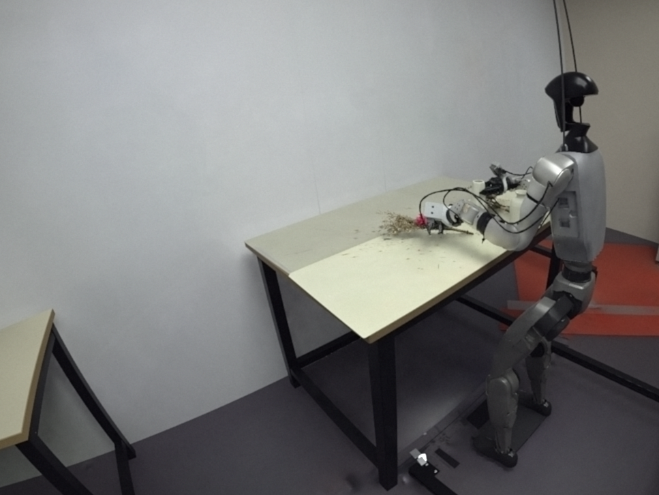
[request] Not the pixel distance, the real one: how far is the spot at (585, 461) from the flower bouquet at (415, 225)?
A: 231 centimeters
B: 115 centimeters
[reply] B
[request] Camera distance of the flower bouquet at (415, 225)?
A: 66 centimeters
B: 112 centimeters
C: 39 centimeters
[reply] B
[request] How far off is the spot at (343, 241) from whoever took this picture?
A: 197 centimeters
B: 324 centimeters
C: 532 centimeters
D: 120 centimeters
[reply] D
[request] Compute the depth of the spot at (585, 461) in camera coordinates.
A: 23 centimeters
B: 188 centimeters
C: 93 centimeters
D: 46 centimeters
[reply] C
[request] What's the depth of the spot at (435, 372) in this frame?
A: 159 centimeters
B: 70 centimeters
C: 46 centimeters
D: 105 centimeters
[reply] A
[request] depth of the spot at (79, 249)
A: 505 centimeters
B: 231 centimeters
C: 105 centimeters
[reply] C
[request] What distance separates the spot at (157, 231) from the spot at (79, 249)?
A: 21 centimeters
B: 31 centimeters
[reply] B
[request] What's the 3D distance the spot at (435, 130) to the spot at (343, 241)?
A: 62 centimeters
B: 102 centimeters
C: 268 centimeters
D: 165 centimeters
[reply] B
